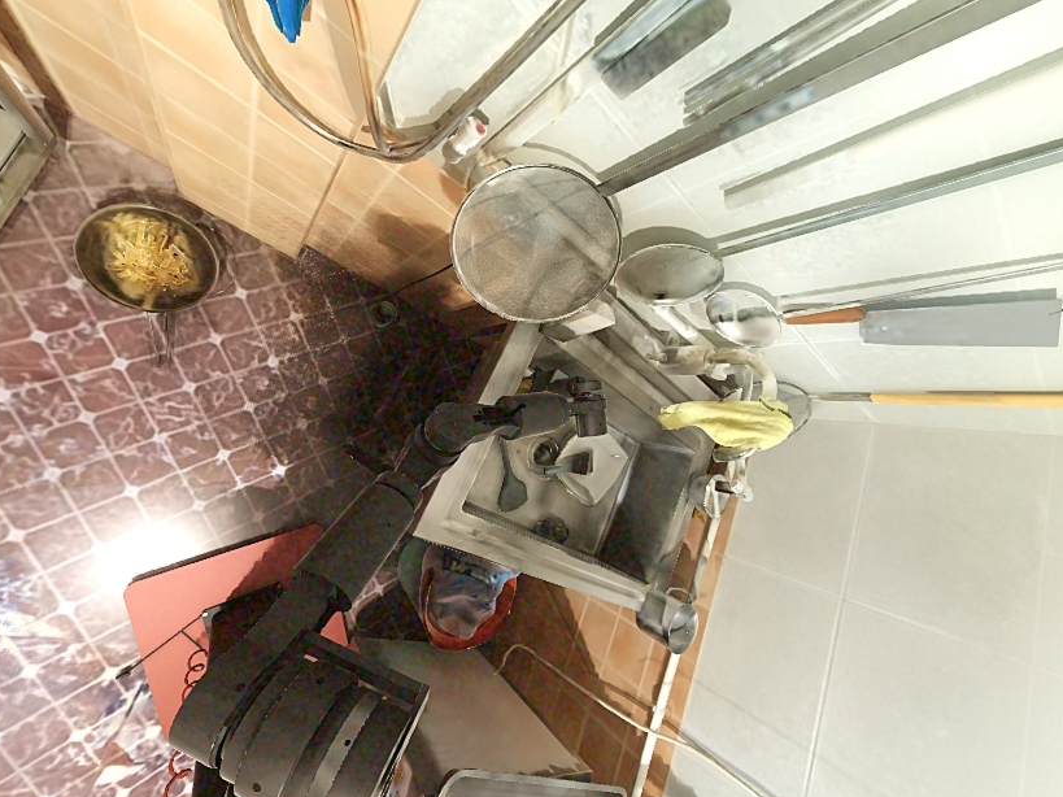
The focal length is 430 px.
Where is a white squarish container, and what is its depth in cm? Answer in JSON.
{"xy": [605, 467], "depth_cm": 132.7}
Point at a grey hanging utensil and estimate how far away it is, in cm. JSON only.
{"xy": [696, 14], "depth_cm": 35.4}
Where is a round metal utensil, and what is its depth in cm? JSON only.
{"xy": [640, 271], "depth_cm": 75.7}
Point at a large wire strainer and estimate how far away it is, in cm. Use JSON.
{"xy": [561, 222], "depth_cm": 70.0}
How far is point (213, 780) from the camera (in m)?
0.698
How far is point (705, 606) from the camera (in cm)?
123.2
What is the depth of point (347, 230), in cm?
114.1
